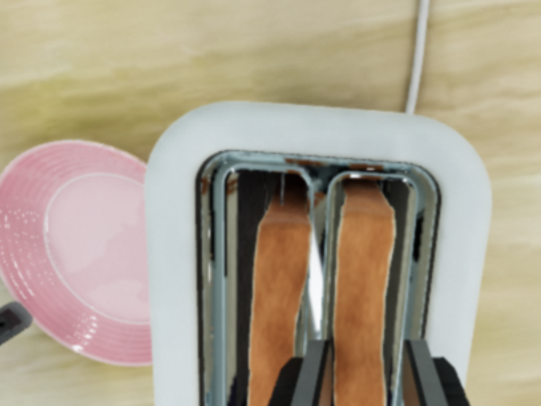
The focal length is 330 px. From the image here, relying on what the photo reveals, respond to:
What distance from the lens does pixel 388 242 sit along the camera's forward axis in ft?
0.30

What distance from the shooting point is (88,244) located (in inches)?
13.15

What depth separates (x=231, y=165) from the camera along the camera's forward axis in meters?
0.14

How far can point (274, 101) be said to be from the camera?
273mm

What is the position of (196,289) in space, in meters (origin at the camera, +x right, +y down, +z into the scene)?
(-0.024, 0.033, 0.144)

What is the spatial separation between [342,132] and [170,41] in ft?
0.73

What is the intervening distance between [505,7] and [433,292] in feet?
0.77

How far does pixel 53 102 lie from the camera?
1.061 ft

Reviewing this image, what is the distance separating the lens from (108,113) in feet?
1.03

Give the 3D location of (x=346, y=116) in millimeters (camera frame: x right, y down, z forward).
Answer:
(29, -31, 113)

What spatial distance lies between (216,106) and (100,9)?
0.23 metres

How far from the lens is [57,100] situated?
322 mm

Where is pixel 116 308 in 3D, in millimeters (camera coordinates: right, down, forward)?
(-121, 91, 348)

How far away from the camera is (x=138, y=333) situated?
1.126 feet

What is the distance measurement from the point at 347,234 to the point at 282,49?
0.21 m

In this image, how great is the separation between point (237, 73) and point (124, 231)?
0.16 metres

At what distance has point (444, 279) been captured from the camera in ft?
0.37
